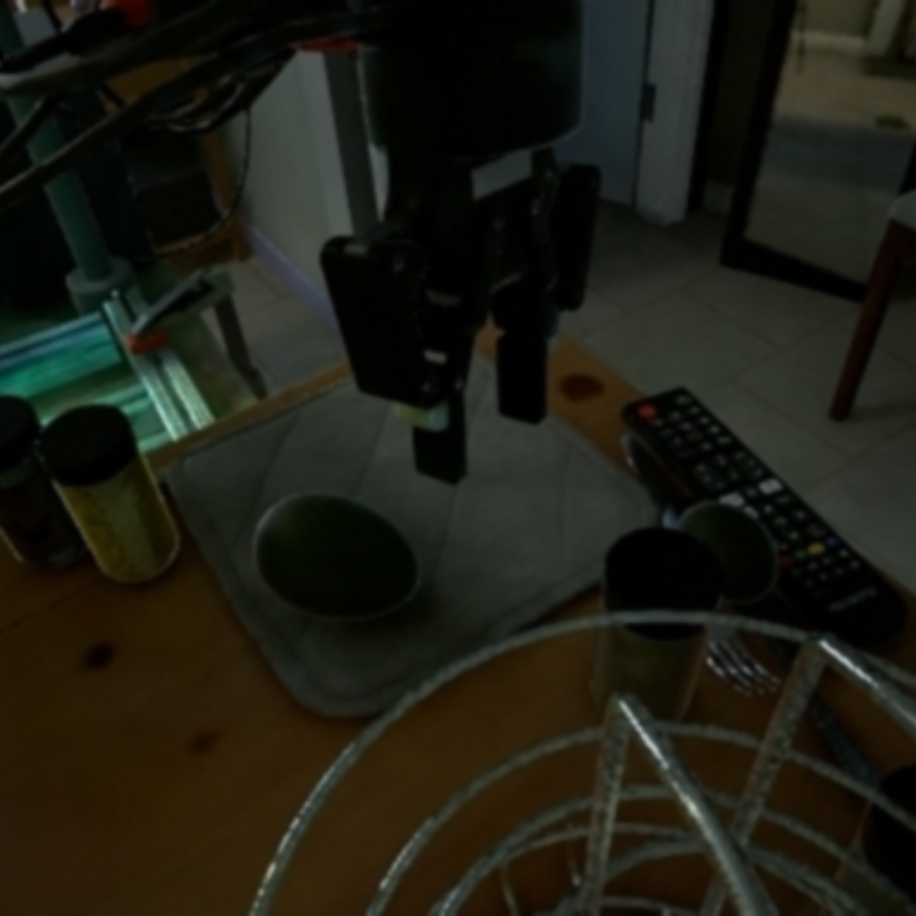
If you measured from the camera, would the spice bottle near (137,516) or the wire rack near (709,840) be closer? the wire rack
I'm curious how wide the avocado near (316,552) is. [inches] about 3.0 in
